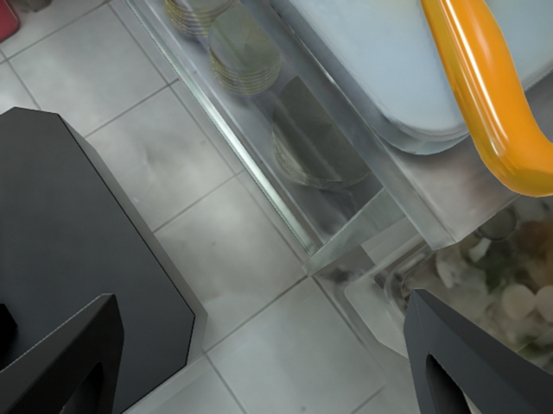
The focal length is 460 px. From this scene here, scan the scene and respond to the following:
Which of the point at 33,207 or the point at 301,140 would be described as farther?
the point at 33,207

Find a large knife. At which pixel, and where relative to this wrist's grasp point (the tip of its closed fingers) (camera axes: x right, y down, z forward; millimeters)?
(516, 150), offset (114, -51, 103)

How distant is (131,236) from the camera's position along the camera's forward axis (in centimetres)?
85.0

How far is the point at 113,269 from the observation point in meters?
0.84

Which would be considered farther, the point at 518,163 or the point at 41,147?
the point at 41,147

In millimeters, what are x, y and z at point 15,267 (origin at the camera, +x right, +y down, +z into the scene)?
(-477, 111, 831)

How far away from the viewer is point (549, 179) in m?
0.21

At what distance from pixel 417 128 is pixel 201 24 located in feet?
2.05

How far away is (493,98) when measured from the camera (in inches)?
8.57

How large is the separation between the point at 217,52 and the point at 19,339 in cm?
60.6

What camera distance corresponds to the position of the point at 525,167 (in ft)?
0.69

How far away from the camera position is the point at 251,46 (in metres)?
0.74

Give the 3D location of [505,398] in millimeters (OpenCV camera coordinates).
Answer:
(34, 29, 68)

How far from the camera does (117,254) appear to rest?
842 mm

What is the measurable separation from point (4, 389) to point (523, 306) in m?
0.65

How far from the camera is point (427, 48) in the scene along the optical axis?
10.03 inches

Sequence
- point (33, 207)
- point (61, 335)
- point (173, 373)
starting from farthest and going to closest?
point (33, 207), point (173, 373), point (61, 335)
